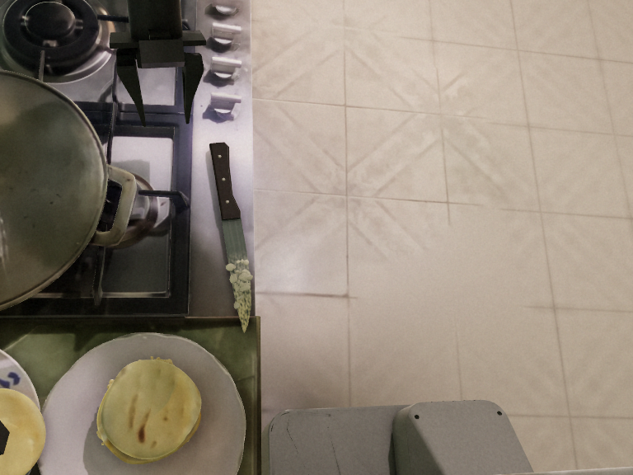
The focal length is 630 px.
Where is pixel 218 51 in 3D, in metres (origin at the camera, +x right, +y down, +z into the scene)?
(-0.142, -0.267, 0.905)

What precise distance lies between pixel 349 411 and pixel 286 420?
0.142m

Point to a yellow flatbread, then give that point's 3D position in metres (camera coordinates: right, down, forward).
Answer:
[152,423], at (-0.172, 0.195, 0.660)

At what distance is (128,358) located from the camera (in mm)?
719

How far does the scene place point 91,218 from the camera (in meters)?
0.740

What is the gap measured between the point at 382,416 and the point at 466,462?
0.237 meters

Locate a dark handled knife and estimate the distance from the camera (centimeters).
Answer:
(223, 172), 81.8 centimeters

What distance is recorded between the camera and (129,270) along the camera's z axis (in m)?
0.771

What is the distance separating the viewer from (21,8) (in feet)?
2.826

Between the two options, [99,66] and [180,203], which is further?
[99,66]

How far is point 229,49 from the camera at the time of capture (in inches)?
35.78

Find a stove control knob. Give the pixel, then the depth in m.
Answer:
(230, 107), 0.859 m

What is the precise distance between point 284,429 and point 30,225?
80.3 cm

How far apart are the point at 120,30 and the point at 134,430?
1.833 ft

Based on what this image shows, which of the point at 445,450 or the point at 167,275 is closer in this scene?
the point at 167,275

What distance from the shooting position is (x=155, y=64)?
627 millimetres

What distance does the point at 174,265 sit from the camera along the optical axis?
77.1cm

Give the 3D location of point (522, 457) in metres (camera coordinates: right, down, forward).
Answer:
(0.404, 0.429, 1.230)

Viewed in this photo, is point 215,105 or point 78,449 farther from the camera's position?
point 215,105

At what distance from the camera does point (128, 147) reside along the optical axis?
2.730ft
